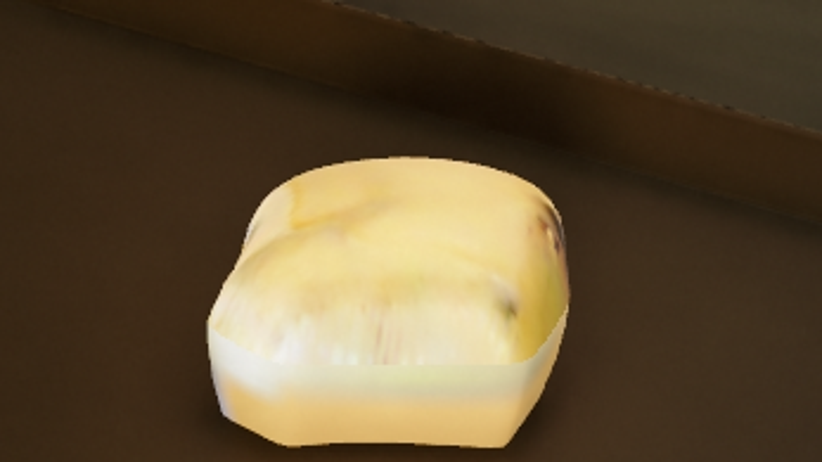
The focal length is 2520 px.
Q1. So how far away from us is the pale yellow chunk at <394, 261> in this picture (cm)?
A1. Approximately 28.0cm.

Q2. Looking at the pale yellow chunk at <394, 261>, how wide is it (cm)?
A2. It's about 4.0cm across.

